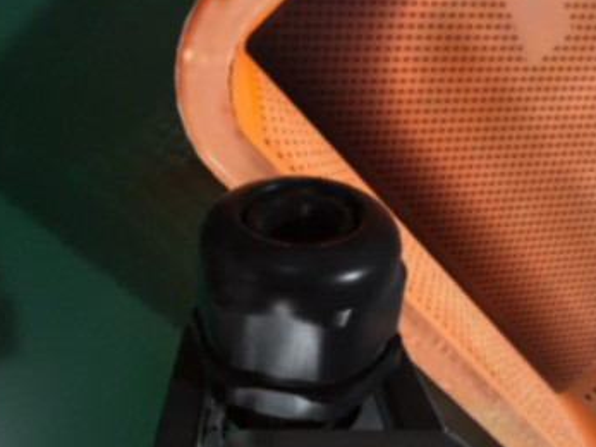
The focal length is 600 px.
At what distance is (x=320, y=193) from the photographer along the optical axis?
0.123 metres

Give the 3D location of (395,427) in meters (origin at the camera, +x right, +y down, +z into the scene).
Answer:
(0.017, 0.037, 0.110)

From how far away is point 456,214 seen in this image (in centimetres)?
30.0

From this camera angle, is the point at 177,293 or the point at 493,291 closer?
the point at 177,293

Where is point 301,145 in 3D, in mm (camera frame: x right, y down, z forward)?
(1, -28, 216)

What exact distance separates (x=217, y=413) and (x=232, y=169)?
72 mm

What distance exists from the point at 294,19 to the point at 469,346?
0.145 meters

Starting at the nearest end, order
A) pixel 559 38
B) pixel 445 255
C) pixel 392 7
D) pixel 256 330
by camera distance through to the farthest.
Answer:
1. pixel 256 330
2. pixel 392 7
3. pixel 559 38
4. pixel 445 255

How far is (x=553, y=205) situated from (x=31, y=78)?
0.822ft

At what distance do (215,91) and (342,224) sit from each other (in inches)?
2.34

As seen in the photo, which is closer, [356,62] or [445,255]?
[356,62]

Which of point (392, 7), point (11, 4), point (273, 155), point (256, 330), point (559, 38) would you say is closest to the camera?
point (256, 330)

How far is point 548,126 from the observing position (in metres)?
0.294

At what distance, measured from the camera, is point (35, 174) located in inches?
9.42

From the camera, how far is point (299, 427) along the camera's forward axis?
0.394 ft

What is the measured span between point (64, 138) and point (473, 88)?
0.581 feet

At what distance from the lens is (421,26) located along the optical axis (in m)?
0.257

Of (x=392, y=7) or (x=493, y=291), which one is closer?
(x=392, y=7)

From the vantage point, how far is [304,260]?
10.0cm

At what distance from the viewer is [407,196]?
0.945 ft

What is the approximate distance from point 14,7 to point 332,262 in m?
0.179

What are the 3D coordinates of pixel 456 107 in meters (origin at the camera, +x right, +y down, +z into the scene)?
(0.070, -0.052, 0.277)

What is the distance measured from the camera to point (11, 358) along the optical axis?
0.268m
